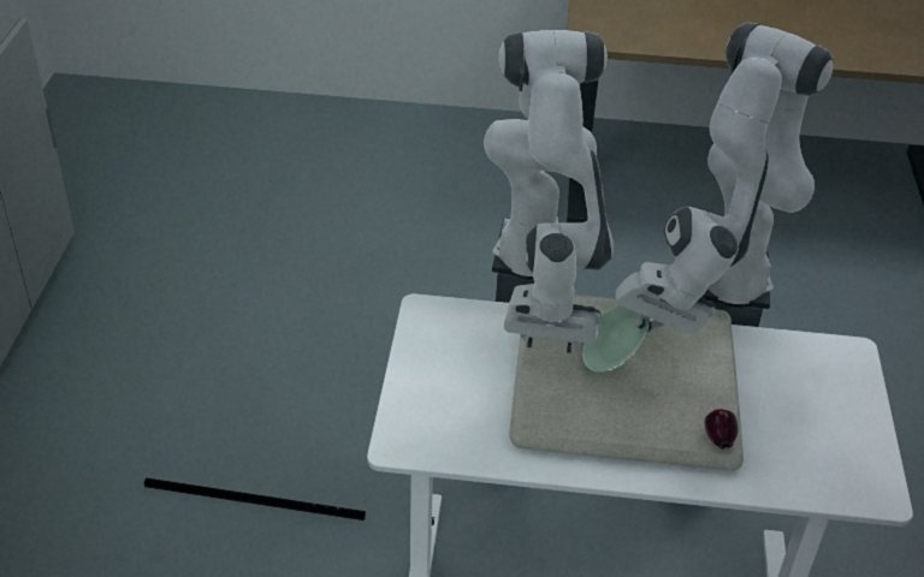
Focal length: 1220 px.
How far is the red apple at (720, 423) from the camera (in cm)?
238.0
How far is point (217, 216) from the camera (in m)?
4.265
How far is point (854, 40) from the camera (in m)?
3.884
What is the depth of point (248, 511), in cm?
329.2
